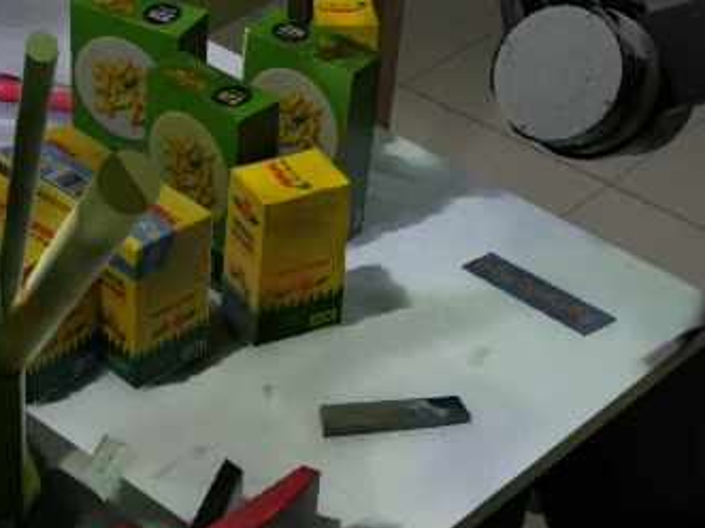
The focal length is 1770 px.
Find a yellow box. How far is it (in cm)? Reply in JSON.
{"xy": [263, 228], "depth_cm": 114.7}
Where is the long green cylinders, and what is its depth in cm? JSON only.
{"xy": [92, 250], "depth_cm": 73.5}
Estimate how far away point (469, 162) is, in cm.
270.2
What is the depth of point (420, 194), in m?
1.35
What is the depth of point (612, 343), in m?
1.22
